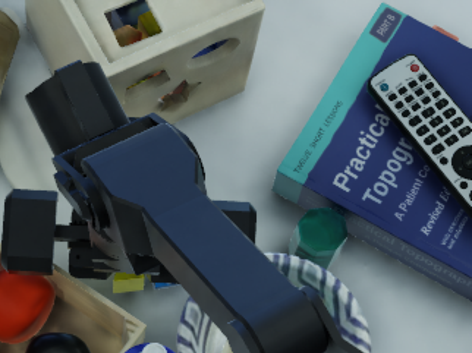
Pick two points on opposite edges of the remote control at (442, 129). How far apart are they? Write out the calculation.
Actual size ≈ 5.1 cm
Edge pixels: (416, 151), (464, 112)
Size in pixels = √((464 − 416)² + (151 − 112)²) = 62 px
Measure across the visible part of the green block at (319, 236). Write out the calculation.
Actual size ≈ 4.4 cm
Edge pixels: (309, 260), (331, 208)
Size in pixels = √((331 − 309)² + (260 − 208)²) = 56 px
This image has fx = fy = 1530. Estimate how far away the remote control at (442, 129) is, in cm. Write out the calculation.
Depth = focal length × actual size ÷ size in pixels = 1530 × 5.1 ÷ 62 = 125.9 cm
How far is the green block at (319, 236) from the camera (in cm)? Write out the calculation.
Depth = focal length × actual size ÷ size in pixels = 1530 × 4.4 ÷ 56 = 120.2 cm
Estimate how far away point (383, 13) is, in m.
1.282
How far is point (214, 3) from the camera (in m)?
1.184
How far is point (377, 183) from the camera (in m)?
1.231
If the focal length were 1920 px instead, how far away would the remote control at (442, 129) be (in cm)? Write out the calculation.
Depth = focal length × actual size ÷ size in pixels = 1920 × 5.1 ÷ 62 = 157.9 cm
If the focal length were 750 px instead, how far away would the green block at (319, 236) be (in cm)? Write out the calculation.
Depth = focal length × actual size ÷ size in pixels = 750 × 4.4 ÷ 56 = 58.9 cm
